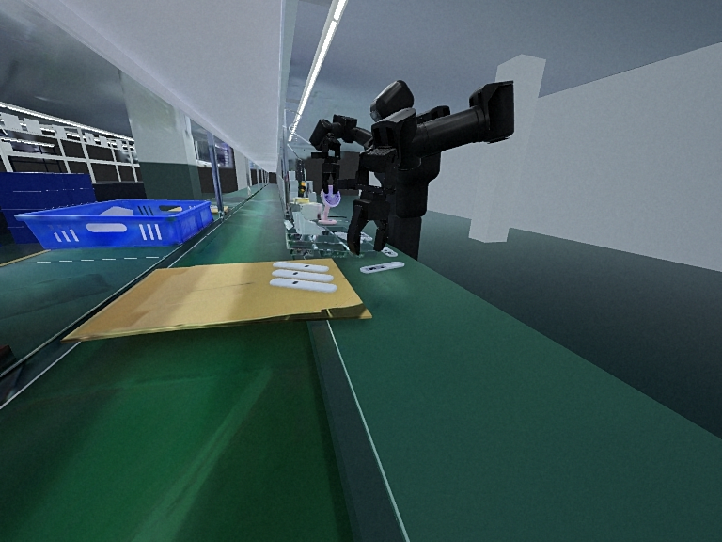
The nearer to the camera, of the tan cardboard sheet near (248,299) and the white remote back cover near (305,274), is the tan cardboard sheet.
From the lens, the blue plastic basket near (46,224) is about 759 millimeters away.
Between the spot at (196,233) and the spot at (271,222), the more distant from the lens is the spot at (271,222).
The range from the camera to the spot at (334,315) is 452 millimeters.
